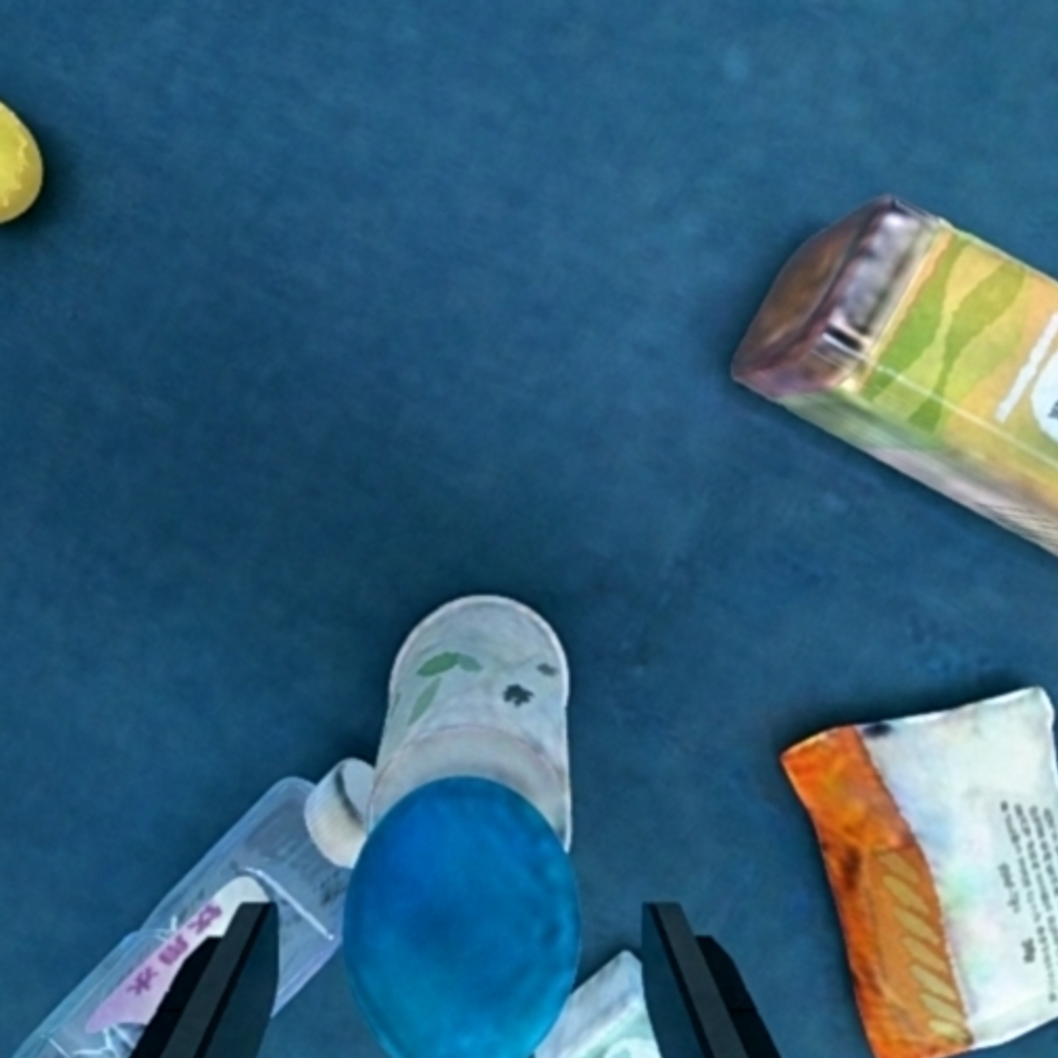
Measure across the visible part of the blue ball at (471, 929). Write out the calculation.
Real size ~ 4.8 cm
Edge pixels: (342, 929), (580, 929)
Apparent size = 580 - 342 = 238 px
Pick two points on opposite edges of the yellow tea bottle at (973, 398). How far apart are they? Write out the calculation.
Real size ~ 7.4 cm
Edge pixels: (927, 484), (1042, 272)
Apparent size = sqrt((1042 - 927)**2 + (484 - 272)**2) = 241 px
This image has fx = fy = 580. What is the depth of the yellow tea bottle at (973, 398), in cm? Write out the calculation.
Depth = focal length * real size / apparent size = 580 * 7.4 / 241 = 17.8 cm
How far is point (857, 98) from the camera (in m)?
0.22
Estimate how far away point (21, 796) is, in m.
0.23
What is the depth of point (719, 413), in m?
0.23
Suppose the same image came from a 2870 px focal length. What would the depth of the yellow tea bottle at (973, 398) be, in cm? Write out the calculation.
Depth = focal length * real size / apparent size = 2870 * 7.4 / 241 = 88.1 cm
